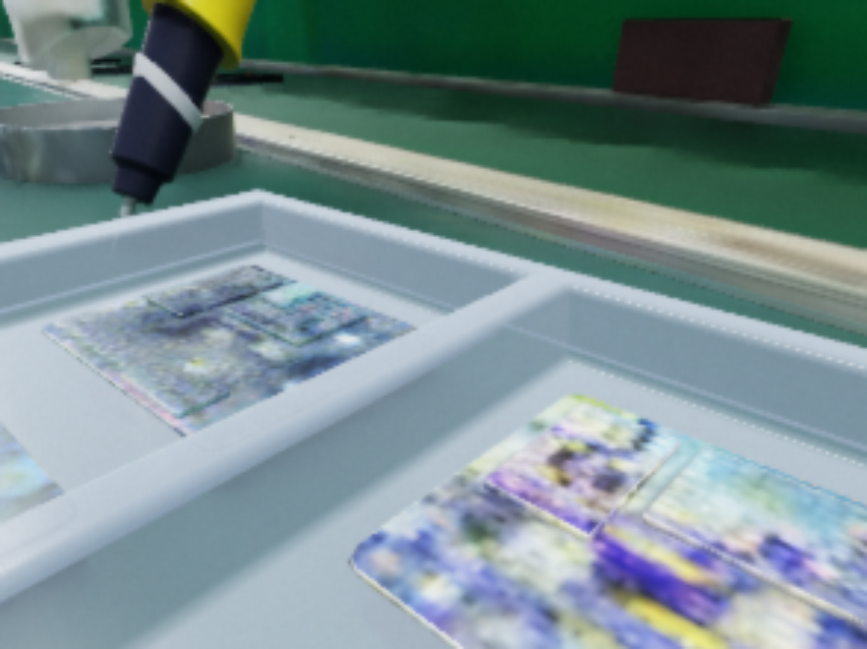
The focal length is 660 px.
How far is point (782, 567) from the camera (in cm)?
7.7
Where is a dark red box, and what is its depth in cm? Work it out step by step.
Position in the image: (718, 66)
Edge pixels: (620, 48), (780, 62)
Span in the image = sqrt((780 - 620)^2 + (62 - 48)^2) = 161 px
True span ≈ 13.3 cm
Distance from the camera = focal length * true span / span in the image = 660 * 13.3 / 161 = 54.5 cm
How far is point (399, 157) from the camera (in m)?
0.329
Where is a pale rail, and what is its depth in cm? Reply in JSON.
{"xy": [838, 278], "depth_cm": 17.4}
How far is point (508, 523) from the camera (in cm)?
8.6
